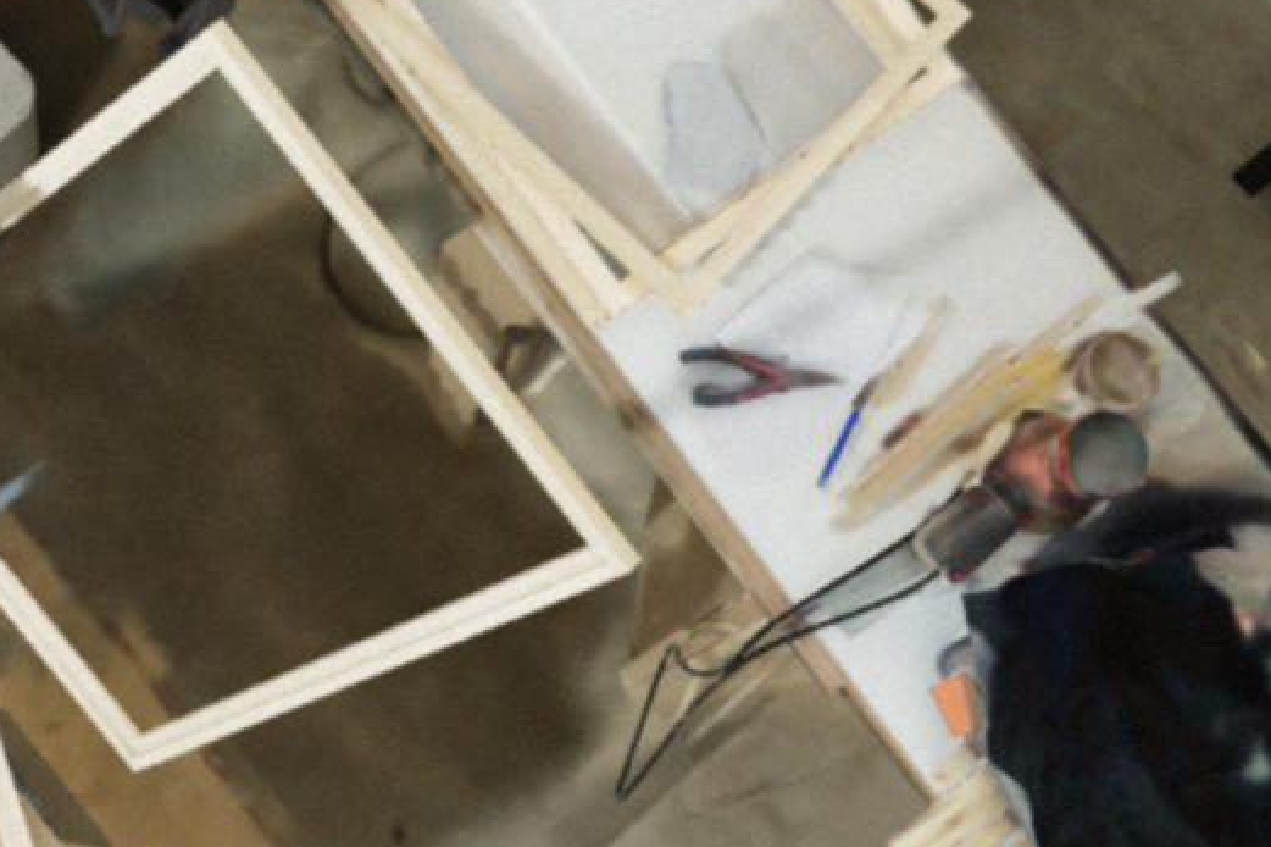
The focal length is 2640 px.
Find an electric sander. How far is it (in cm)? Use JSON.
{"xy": [1057, 484], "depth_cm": 233.0}
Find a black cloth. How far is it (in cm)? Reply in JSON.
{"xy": [1240, 716], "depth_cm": 221.2}
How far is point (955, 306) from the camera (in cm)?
246.5
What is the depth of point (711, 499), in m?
2.376
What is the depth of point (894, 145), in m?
2.508
